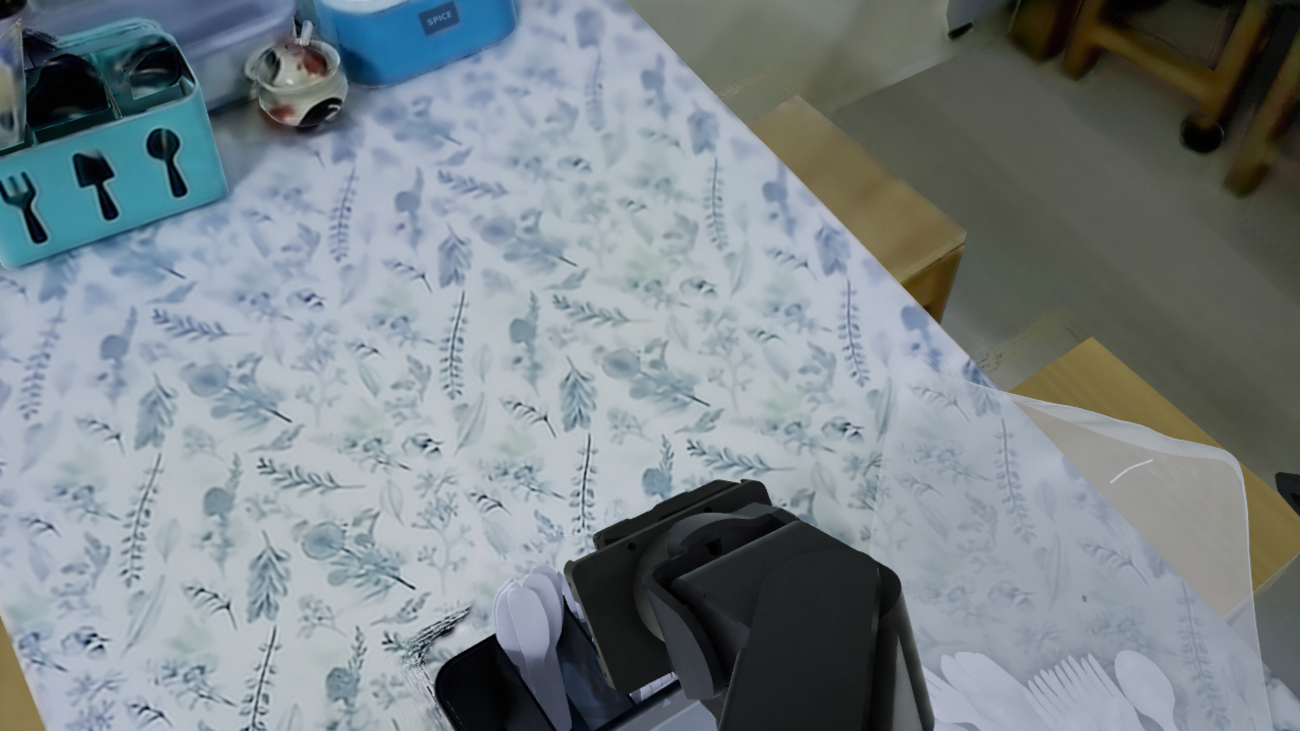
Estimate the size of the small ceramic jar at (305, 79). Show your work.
Actual size ≈ 8.0 cm
Endpoints: (268, 114), (337, 51)
Size in the image = √((337 − 268)² + (114 − 51)²) = 93 px
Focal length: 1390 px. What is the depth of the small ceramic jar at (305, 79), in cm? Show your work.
Distance = focal length × actual size ÷ size in the image = 1390 × 8.0 ÷ 93 = 119.6 cm
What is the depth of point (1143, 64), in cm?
229.1
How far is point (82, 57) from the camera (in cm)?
109.9
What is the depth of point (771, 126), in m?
1.665
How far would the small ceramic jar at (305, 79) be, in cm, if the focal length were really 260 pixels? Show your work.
Distance = focal length × actual size ÷ size in the image = 260 × 8.0 ÷ 93 = 22.4 cm
